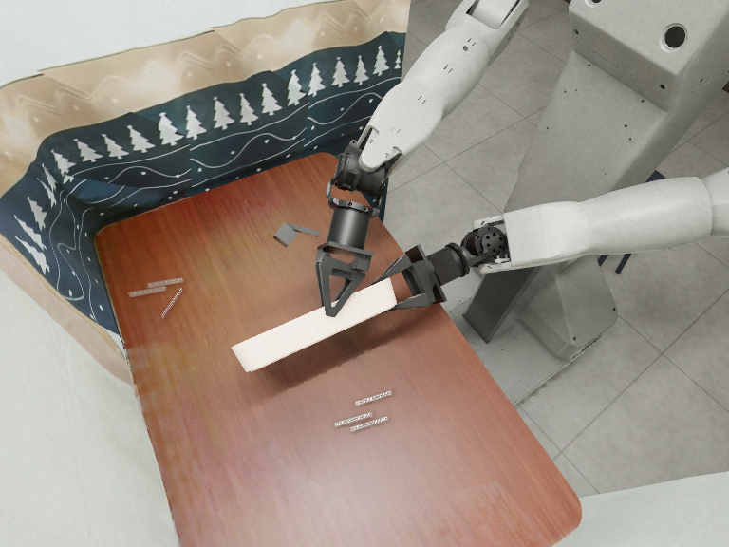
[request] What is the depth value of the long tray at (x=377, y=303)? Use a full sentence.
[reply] Measured from the camera, the long tray at (x=377, y=303) is 66.2 centimetres away.
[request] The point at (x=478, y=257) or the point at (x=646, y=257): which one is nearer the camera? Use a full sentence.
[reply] Weighing the point at (x=478, y=257) against the point at (x=646, y=257) for camera distance, the nearer is the point at (x=478, y=257).
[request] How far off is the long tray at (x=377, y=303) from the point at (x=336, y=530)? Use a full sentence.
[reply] The distance separating the point at (x=336, y=530) and the long tray at (x=377, y=303) is roughly 37.1 centimetres.
